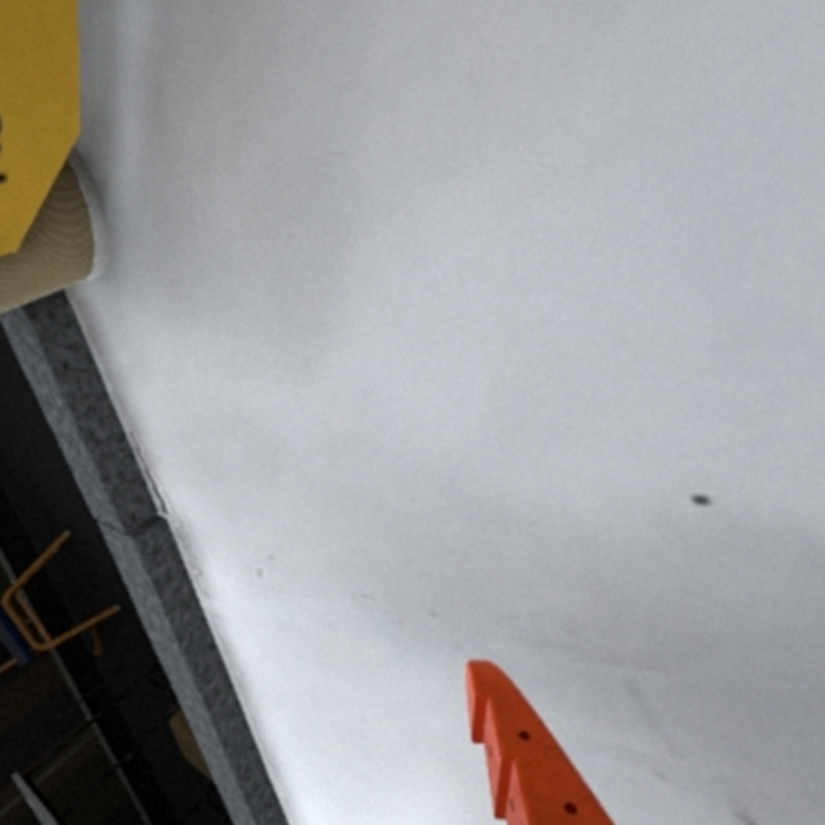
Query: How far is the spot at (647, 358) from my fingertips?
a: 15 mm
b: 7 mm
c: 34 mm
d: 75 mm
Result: d: 75 mm
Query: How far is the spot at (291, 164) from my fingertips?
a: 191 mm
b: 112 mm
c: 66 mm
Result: b: 112 mm
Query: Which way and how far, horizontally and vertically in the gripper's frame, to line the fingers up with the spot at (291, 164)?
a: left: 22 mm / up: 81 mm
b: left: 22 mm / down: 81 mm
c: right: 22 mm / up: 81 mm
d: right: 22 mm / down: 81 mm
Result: a: left: 22 mm / up: 81 mm
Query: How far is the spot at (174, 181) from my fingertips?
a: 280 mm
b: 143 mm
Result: b: 143 mm
